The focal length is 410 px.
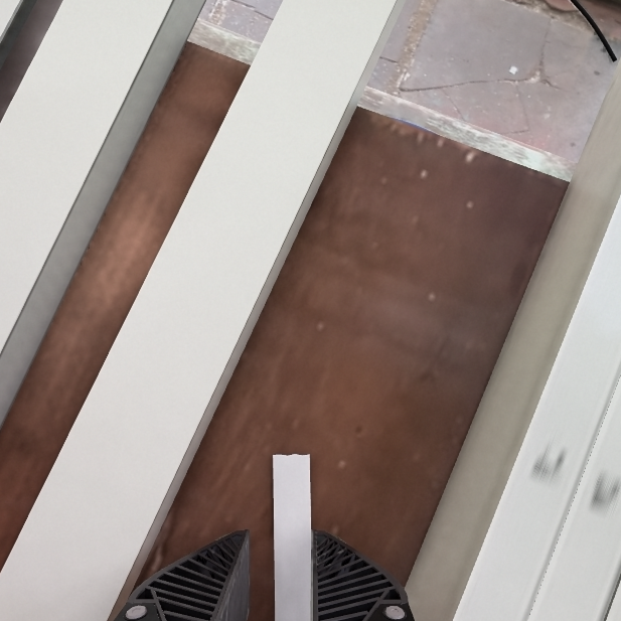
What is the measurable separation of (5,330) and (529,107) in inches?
61.27

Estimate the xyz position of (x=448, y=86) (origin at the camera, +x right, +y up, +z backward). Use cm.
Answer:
(44.5, 72.4, -131.9)

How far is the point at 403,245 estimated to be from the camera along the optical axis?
16.7 cm

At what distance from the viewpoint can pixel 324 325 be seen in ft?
0.541

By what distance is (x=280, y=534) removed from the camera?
0.155 metres

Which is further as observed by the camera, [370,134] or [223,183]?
[370,134]

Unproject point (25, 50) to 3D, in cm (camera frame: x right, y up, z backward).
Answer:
(-12.4, 11.3, -17.9)

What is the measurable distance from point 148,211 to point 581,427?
0.566 feet

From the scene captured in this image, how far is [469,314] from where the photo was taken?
0.537 ft

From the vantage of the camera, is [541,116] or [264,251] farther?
[541,116]

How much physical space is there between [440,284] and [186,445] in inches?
4.46

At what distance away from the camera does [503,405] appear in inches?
5.53

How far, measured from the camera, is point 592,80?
1307 mm

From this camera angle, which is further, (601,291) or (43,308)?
(43,308)

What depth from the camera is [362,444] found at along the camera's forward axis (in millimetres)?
160

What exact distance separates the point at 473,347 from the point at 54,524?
0.164m

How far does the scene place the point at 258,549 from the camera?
0.157 meters

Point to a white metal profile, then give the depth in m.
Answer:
[112,495], 0.142 m
